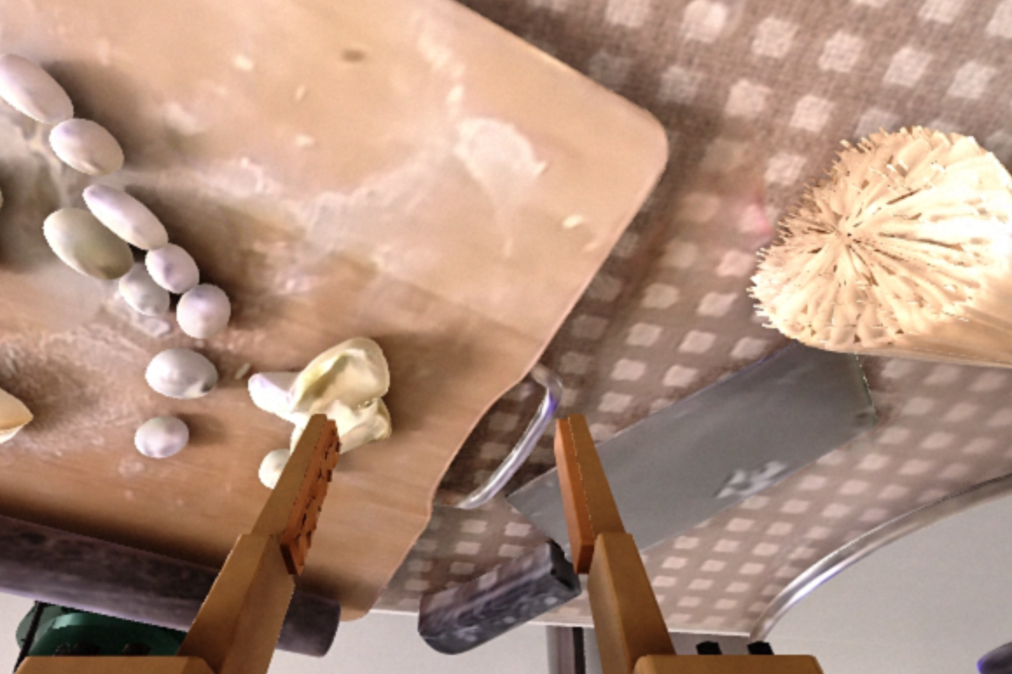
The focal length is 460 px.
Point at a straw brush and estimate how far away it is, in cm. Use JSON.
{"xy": [939, 271], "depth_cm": 12.8}
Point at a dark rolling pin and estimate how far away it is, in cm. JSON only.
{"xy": [30, 550], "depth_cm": 19.1}
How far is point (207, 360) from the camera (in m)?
0.17
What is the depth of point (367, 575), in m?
0.23
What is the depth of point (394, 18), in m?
0.12
